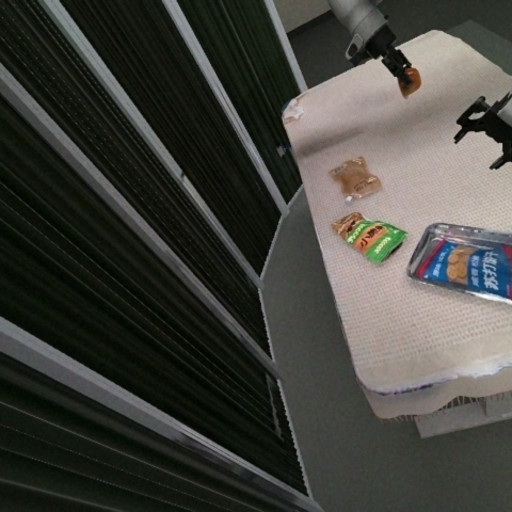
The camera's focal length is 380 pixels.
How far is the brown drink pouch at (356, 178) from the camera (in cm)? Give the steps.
Physical size: about 10.4 cm
Opposite edges: (340, 189), (368, 170)
Size in pixels = sqrt((368 - 340)^2 + (189 - 170)^2) = 34 px
Depth = focal length * physical size / size in pixels = 380 * 10.4 / 34 = 116.2 cm
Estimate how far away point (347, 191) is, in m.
1.143
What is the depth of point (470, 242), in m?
0.867
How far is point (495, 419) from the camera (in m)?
1.233
